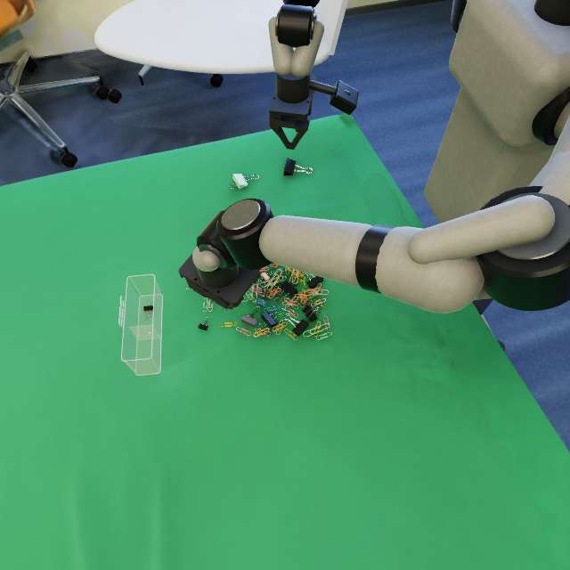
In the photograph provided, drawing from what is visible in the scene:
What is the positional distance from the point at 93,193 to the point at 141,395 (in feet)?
1.425

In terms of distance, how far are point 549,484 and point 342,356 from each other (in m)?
0.340

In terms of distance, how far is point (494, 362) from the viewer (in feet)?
2.552

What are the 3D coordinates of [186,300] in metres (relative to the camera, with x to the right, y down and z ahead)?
(-0.169, 0.027, 0.839)

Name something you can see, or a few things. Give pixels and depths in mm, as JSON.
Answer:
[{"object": "clear plastic organizer", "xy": [133, 320], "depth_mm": 791}, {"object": "office chair", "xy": [12, 89], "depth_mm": 2020}]

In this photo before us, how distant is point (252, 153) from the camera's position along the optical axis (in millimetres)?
1008

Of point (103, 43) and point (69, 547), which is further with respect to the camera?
point (103, 43)

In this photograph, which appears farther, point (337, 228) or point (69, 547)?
point (69, 547)

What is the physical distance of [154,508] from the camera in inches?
26.66

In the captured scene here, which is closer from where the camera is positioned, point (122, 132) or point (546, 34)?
point (546, 34)

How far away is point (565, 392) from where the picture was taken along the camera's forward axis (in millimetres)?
1520

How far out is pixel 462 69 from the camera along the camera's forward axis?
2.222 feet

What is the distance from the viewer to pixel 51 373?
77.6 centimetres

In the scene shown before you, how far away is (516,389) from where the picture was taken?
755 mm

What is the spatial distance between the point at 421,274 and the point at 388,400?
395 mm

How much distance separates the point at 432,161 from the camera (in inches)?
78.90

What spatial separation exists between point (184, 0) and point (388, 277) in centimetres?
180.2

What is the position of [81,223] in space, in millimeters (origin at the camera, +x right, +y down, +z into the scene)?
(-385, -115, 923)
